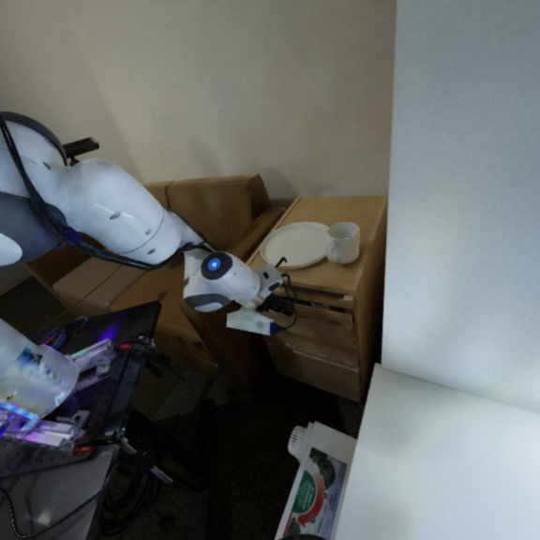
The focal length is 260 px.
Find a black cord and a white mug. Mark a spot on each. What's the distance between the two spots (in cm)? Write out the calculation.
Black cord: at (31, 535), depth ≈ 43.6 cm
White mug: at (344, 248), depth ≈ 74.5 cm
Gap across the image ≈ 79.8 cm
Depth gap = 74.5 - 43.6 = 30.9 cm
Straight-line distance = √(gap across the image² + depth gap²) = √(79.8² + 30.9²) = 85.6 cm
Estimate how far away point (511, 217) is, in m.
0.240
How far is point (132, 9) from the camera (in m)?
1.211
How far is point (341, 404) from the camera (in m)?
1.179
